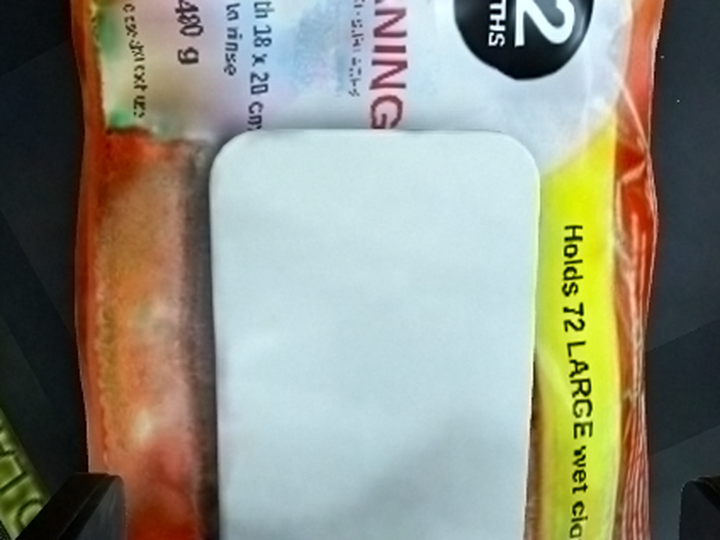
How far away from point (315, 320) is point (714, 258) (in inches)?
4.79

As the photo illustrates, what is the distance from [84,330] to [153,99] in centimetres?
5.7

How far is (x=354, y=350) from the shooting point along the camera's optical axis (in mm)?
114

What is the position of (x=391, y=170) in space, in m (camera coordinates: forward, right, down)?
(0.105, 0.006, -0.020)

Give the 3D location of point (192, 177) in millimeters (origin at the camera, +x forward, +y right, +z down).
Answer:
(115, -36, -20)

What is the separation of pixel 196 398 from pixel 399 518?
0.05 metres

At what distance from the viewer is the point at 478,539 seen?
0.407ft

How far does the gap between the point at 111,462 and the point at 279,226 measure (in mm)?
70

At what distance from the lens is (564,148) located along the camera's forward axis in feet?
0.38

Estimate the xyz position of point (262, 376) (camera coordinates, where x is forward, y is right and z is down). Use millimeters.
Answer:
(114, -20, 21)

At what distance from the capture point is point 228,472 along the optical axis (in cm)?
11.9

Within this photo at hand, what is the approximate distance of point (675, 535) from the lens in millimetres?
179

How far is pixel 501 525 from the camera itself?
123 millimetres

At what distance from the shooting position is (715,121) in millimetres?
150

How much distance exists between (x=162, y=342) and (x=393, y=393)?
5.3 cm

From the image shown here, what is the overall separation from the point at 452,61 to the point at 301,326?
0.205ft

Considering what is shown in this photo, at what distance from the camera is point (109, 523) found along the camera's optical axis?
0.255 feet

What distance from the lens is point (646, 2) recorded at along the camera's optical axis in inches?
4.53
